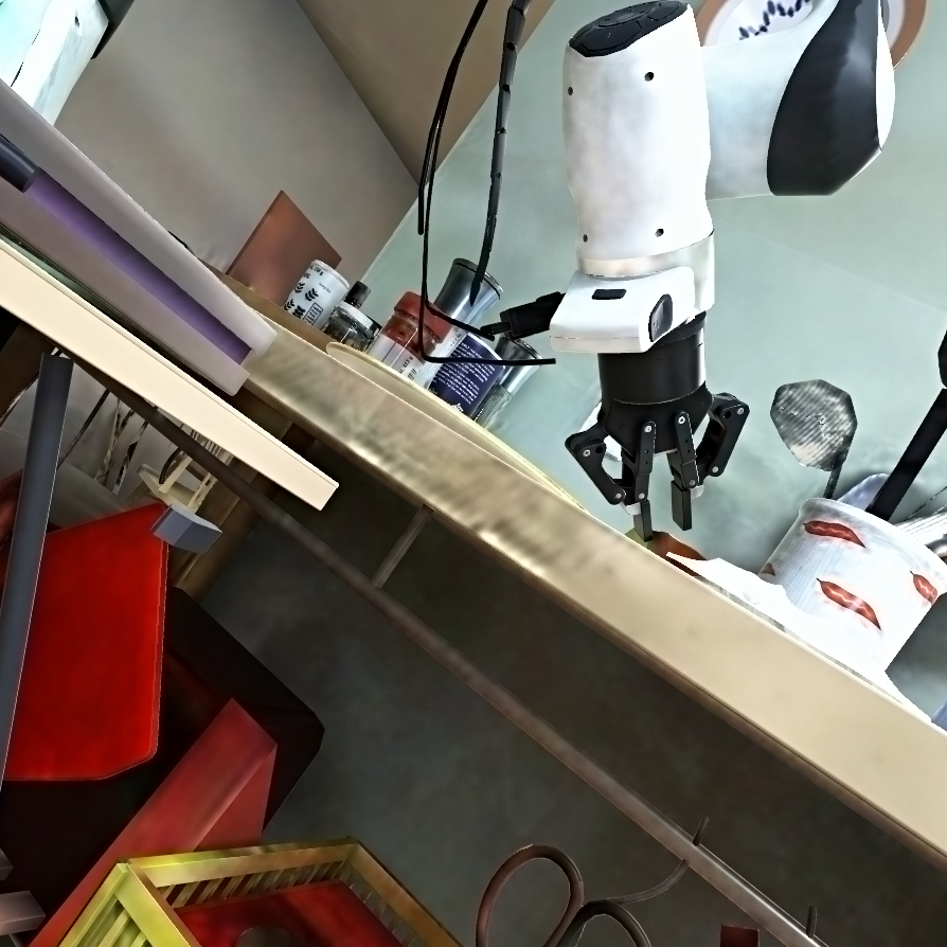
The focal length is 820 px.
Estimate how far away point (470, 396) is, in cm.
92.9
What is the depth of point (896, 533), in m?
0.703
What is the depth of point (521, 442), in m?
1.051
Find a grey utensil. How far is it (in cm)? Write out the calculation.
Position in the image: (807, 420)
Opposite edges: (772, 421), (849, 447)
Size in pixels = √((849 - 772)² + (447 - 421)²) = 81 px
True size ≈ 6.9 cm
Distance from the camera = focal length × true size / size in pixels = 820 × 6.9 / 81 = 69.9 cm
